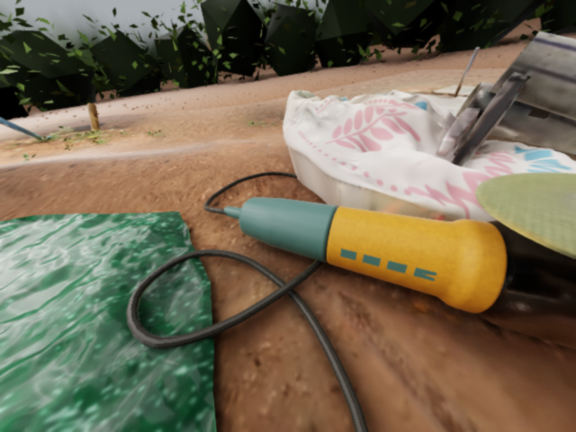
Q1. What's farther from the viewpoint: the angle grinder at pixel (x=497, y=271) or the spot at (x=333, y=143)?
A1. spot at (x=333, y=143)

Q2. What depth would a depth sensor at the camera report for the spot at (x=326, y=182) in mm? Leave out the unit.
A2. 240

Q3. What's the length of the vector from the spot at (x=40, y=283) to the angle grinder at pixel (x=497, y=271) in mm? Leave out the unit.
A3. 374

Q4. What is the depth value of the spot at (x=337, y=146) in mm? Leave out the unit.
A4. 249

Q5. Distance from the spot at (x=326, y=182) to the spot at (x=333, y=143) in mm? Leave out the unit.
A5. 59

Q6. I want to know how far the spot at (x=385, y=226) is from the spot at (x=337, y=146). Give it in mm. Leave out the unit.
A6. 150

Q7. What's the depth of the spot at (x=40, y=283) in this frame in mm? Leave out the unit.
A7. 180

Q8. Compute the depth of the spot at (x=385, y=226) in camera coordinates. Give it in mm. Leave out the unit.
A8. 139

